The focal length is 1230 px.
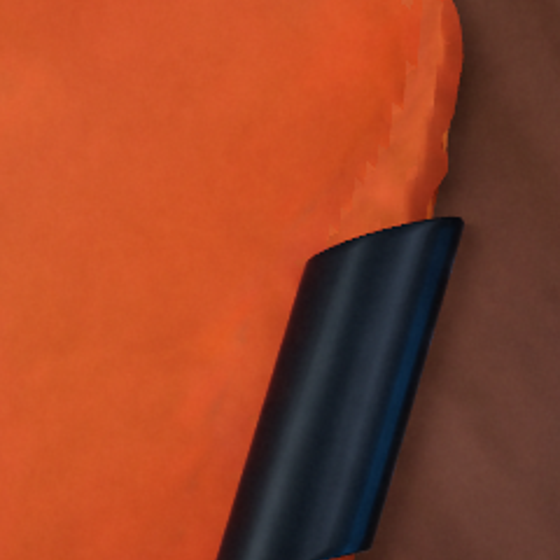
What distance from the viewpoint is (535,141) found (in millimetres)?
181

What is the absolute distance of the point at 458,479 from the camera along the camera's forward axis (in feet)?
0.56

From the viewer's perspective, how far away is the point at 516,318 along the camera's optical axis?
175 millimetres

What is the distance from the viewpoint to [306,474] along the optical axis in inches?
6.48

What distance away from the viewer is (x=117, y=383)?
17.7cm

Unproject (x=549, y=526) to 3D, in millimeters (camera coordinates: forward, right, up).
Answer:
(168, 37, -34)

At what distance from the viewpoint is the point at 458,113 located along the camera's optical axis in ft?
0.60

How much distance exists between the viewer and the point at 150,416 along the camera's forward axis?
0.17 metres

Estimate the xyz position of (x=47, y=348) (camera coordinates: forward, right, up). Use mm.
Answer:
(179, -34, -10)

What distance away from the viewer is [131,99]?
0.19 metres

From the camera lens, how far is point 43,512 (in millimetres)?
174

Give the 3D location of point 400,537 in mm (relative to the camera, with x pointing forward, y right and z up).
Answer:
(170, 17, -36)
